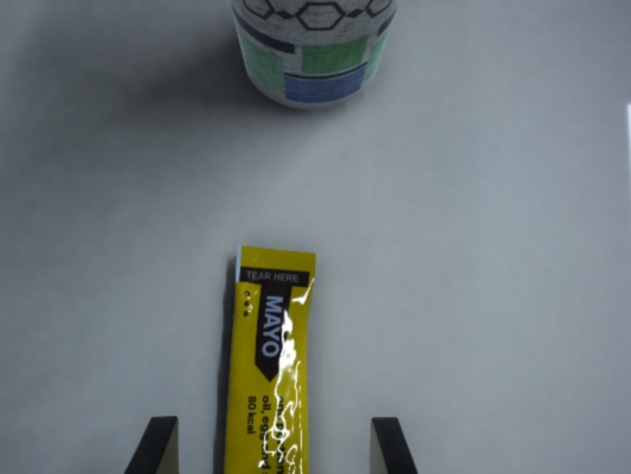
Find the real distance, not the image one, between the yellow packet at (284, 287) and point (283, 56). I need it in inches.
The distance is about 3.5 in.
What distance is the yellow packet at (284, 287) from the camera at (inches)?
I'd say 9.4 in.
Any idea how far point (341, 91) is from point (252, 14) (inches)?
Around 2.1 in.
Let me know the depth of point (283, 56). I need it in inches.
That's 10.0 in.
Tell me how far into the scene point (246, 37) sits, measured from the camera. I need it in inches.
I'd say 10.2 in.
depth of point (341, 91) relative to point (262, 353), how much more
I need it in inches.
About 2.0 in.
camera to point (262, 33) distance pls
I need it in inches.
Depth: 9.7 in.
